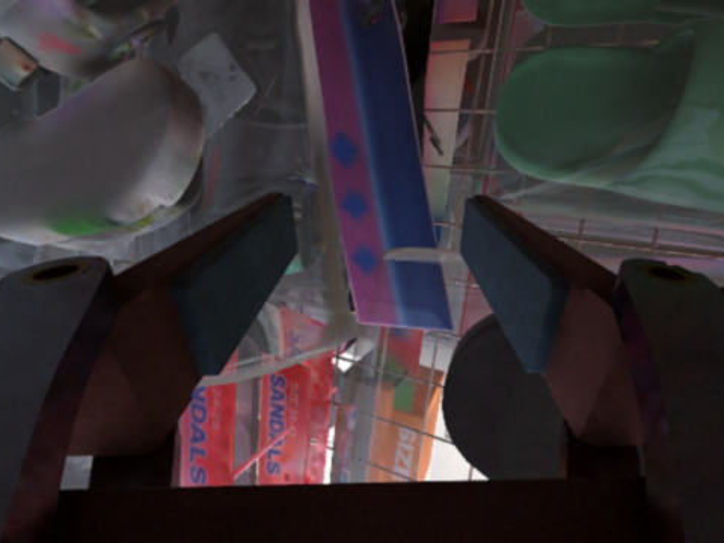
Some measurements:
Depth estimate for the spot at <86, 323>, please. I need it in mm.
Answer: about 33 mm
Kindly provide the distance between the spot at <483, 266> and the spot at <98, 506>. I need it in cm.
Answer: about 7.9 cm
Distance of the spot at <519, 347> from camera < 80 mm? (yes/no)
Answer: yes
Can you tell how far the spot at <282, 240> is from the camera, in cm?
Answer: about 9.5 cm
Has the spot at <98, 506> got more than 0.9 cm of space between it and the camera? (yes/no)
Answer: yes
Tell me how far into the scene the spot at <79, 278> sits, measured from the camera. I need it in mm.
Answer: about 40 mm
